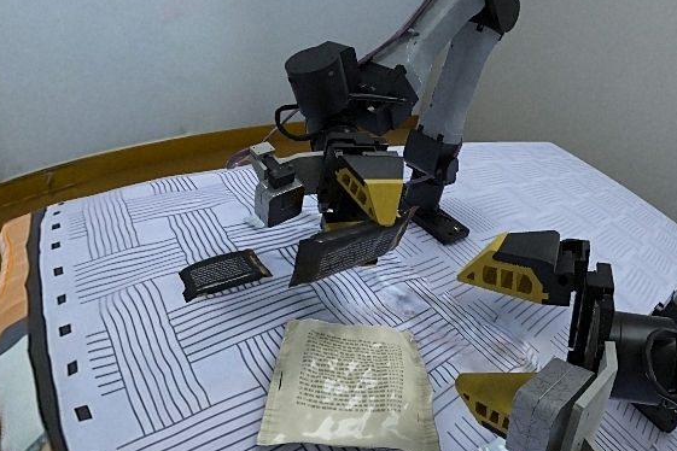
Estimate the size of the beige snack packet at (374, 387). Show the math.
Physical size ≈ 15.5 cm
Opposite edges: (271, 380), (433, 391)
Size in the image = sqrt((433 - 271)^2 + (391 - 380)^2) = 162 px
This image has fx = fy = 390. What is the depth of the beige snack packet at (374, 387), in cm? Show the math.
Distance from the camera = focal length * physical size / size in the image = 390 * 15.5 / 162 = 37.3 cm
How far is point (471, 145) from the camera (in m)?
1.157
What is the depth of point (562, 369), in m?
0.170
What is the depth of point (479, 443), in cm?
36.8
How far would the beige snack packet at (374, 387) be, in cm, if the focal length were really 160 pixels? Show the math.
Distance from the camera = focal length * physical size / size in the image = 160 * 15.5 / 162 = 15.3 cm
